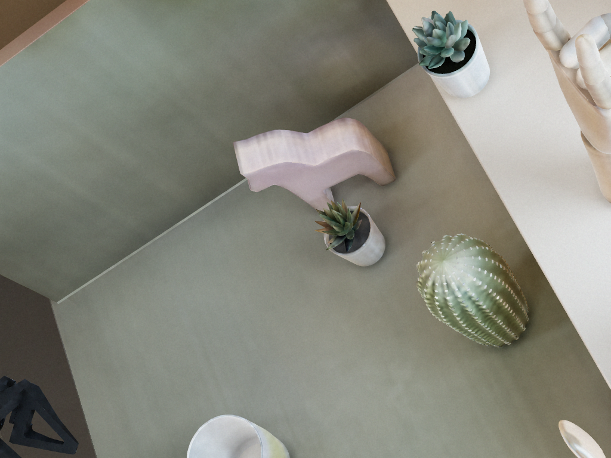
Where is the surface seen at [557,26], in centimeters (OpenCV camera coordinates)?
(19.1, -15.3, 89.3)

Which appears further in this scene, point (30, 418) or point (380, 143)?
point (380, 143)

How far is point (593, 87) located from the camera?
2.833 ft

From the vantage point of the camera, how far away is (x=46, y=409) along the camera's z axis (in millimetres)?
1204

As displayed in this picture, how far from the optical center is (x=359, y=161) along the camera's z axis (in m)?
1.36

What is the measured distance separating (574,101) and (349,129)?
44.6cm

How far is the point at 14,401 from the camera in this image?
1.20m

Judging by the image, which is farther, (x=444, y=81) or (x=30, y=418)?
(x=30, y=418)

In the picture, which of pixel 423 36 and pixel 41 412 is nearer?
pixel 423 36

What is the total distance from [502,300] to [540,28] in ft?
1.17

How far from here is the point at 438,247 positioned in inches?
45.25

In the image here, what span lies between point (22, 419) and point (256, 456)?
0.28 meters

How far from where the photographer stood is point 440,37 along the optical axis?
3.625ft

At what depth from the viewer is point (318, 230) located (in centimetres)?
132.6

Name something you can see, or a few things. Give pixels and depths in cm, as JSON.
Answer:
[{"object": "small potted succulent", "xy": [342, 231], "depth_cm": 131.8}]

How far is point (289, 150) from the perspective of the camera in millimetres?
1333

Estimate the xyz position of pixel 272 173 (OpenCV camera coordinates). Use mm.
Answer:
(-37, -63, 1337)

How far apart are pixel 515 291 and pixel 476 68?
237 millimetres
